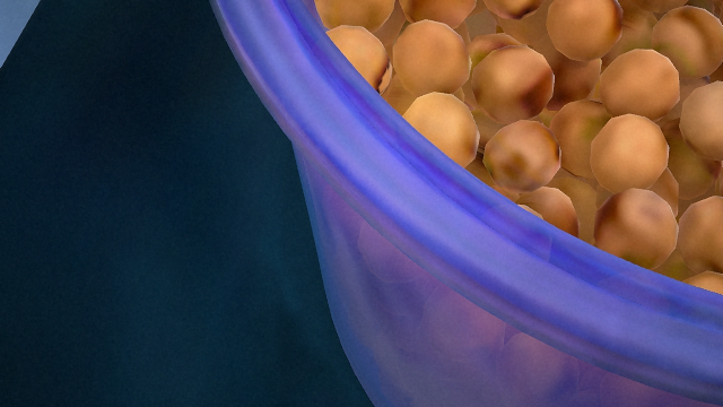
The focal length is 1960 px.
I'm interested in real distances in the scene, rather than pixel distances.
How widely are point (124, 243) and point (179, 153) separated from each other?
2.9 cm

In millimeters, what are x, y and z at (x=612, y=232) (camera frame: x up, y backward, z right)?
(-6, -397, 51)

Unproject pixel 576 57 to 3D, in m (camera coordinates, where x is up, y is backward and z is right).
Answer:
(0.032, -0.424, 0.047)

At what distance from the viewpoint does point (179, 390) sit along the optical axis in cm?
46.8

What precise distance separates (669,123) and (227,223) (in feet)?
0.393

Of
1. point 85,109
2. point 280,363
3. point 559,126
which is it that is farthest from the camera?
point 85,109

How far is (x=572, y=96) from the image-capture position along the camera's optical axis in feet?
1.418

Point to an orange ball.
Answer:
[639,141]

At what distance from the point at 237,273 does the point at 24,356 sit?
0.056 meters

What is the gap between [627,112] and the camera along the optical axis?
416mm

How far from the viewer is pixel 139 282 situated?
48.1 centimetres

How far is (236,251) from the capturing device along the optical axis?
0.486 m

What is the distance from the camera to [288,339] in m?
0.475

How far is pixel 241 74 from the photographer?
1.671ft

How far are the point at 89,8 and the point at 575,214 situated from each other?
0.547 ft

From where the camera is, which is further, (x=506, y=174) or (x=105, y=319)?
(x=105, y=319)

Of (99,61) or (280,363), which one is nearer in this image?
(280,363)

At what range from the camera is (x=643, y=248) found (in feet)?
1.299
